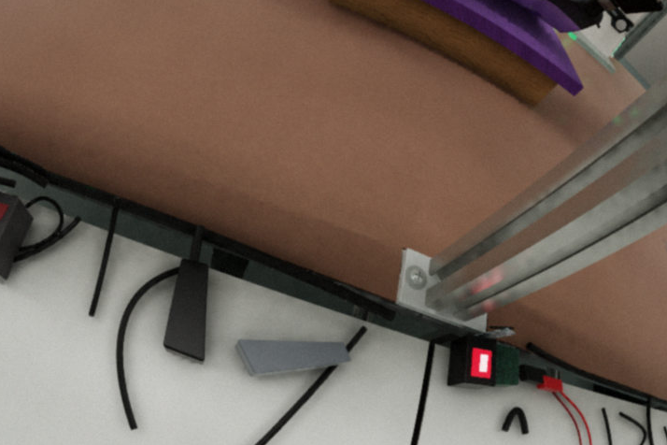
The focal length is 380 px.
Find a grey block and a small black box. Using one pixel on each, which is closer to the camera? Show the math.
Grey block: at (313, 357), depth ≈ 22.1 cm
Small black box: at (499, 361), depth ≈ 26.1 cm
Depths: 22.1 < 26.1
Answer: grey block
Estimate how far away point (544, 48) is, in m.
0.373
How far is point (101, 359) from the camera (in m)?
0.204
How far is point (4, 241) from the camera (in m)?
0.185
